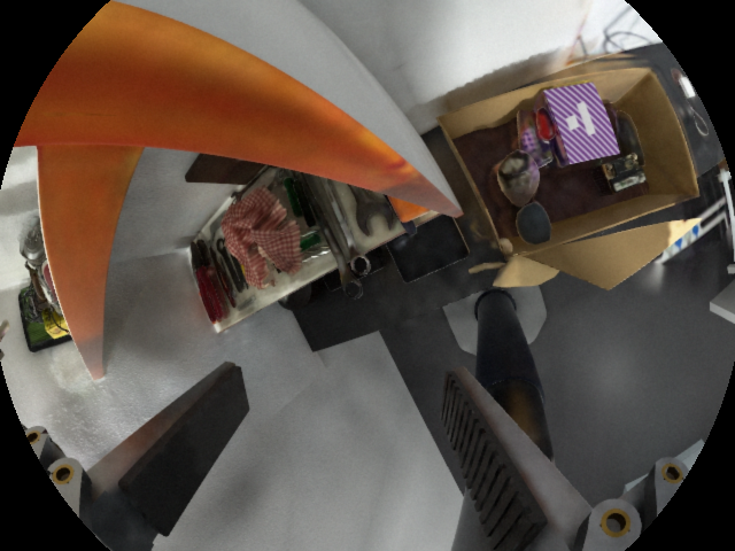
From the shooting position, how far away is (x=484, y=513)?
38 mm

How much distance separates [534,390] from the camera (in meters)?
0.439

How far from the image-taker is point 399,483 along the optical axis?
100.1 cm

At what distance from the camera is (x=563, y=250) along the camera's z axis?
0.378 m

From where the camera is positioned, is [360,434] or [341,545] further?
[360,434]

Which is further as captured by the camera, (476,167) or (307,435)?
(307,435)

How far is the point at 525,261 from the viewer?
0.414 meters

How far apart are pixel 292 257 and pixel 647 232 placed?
70.8 centimetres

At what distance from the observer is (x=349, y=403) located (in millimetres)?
1013

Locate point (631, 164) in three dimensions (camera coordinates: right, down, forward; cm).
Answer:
(59.0, -24.8, 32.6)

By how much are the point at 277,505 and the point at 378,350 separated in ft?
3.141

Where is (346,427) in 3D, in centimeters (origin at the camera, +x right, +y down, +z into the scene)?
(-8.6, 61.7, 92.9)

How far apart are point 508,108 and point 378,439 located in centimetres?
131.8

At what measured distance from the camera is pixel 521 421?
0.347 meters

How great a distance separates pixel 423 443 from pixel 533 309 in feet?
3.364

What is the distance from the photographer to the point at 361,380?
1147mm

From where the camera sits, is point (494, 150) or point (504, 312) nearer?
point (494, 150)
